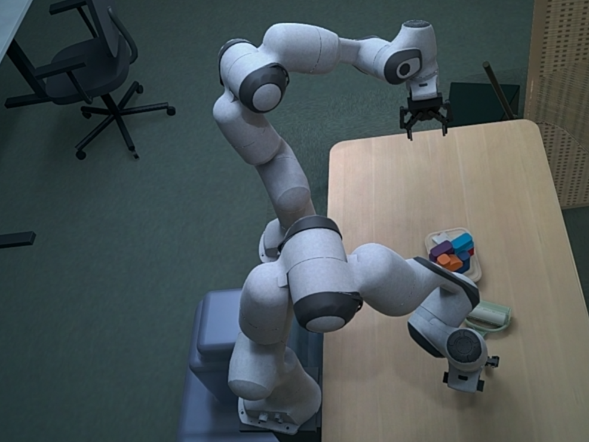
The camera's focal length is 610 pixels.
Q: If I'm looking through this camera, how far away is the green lint roller at 502,319?
A: Around 157 cm.
Q: Which of these is closer to the viewer: point 585,89 or point 503,416?
A: Point 503,416 is closer.
Q: what depth is point 493,344 at
A: 158 cm, roughly.
Q: Tell me the distance between the camera and point 389,315.
A: Roughly 116 cm.
Q: In terms of distance from the camera, does point 555,229 exceed point 333,240?
A: Yes.
Q: How far back from the lens is point 533,270?
A: Close to 168 cm.
Q: How far does the green lint roller at 502,319 sit from point 503,416?
A: ~24 cm
